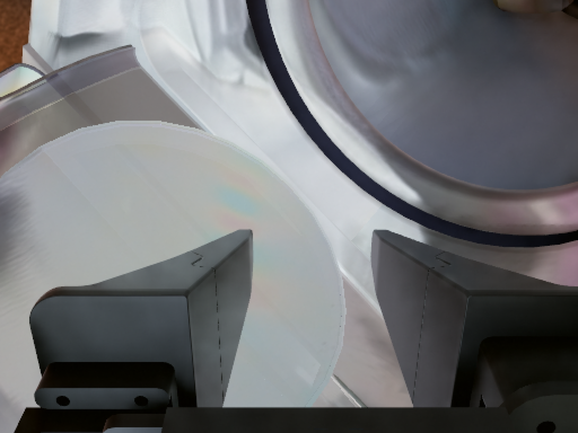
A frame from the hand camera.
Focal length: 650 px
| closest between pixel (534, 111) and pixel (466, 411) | pixel (466, 411) |
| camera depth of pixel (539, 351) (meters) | 0.114 |
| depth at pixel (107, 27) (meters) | 0.327 |
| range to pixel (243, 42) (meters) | 0.330 |
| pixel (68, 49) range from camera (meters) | 0.326 |
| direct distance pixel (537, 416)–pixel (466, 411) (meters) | 0.018 |
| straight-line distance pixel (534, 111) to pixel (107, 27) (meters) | 0.254 |
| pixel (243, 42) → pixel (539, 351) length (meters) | 0.253 |
